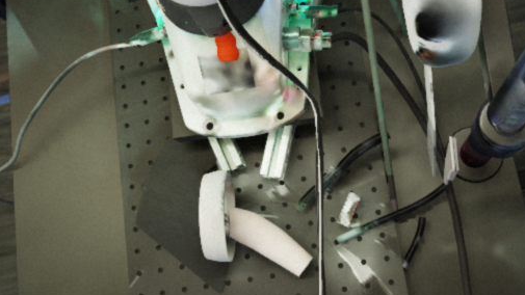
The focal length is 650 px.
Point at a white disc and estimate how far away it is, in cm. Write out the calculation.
Location: (215, 185)
Edge pixels: (215, 260), (261, 216)
Size in pixels = √((261 - 215)² + (260 - 216)²) = 64 px
Physical size ≈ 7.1 cm
Distance from the camera = focal length · physical size / size in pixels = 650 · 7.1 / 64 = 72.1 cm
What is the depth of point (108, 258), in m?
0.768
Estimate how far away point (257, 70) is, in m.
0.660
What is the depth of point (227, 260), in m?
0.677
